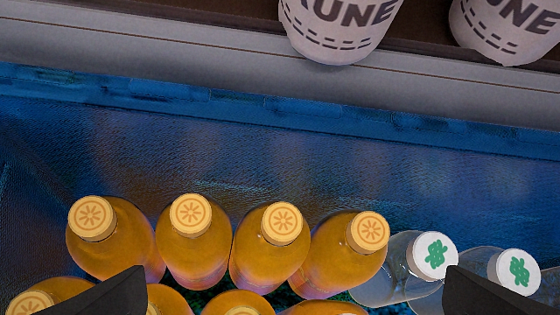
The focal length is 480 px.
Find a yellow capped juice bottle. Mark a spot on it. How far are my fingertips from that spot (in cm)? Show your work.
Where the fingertips would meet: at (295, 282), depth ~ 14.4 cm
Yellow capped juice bottle: at (187, 227), depth ~ 33.9 cm
Ahead = object depth - fingertip depth = 33.9 - 14.4 = 19.5 cm
Right of the fingertips ~ -7.0 cm
Down from the fingertips ~ 1.2 cm
Straight-line distance = sqrt(ahead**2 + right**2 + down**2) = sqrt(19.5**2 + (-7.0)**2 + 1.2**2) = 20.8 cm
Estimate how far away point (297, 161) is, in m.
0.330
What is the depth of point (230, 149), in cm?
31.8
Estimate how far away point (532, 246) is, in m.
0.500
